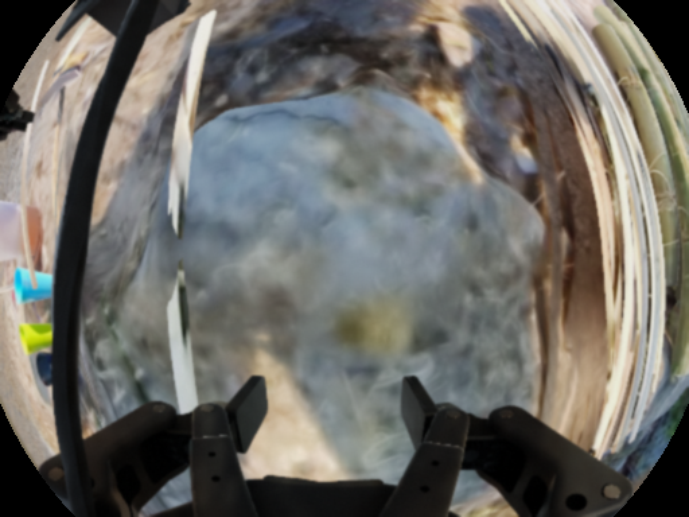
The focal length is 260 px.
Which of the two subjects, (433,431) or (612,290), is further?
(612,290)

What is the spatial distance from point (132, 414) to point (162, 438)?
1.3cm

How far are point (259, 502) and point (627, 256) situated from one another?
453 millimetres

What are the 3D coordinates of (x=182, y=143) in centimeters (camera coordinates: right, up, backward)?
(-17.1, 12.2, -21.5)

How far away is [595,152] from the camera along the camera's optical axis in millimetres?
221

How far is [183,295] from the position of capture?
0.205 metres

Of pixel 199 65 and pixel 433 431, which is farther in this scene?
pixel 199 65

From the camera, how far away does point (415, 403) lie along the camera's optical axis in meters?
0.089

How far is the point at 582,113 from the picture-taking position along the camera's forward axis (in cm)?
22.4

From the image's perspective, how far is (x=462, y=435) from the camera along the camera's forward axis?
0.186 feet

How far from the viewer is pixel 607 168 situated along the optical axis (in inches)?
8.62

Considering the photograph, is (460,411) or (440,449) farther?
(460,411)

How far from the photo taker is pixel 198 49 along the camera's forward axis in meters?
0.229

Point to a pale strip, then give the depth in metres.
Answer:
[182, 158], 0.213 metres

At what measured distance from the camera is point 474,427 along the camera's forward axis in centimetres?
6.6

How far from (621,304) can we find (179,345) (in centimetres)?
55.5

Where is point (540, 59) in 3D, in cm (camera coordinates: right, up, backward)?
(33.2, 33.7, -25.0)

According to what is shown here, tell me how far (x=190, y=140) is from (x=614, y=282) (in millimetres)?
559
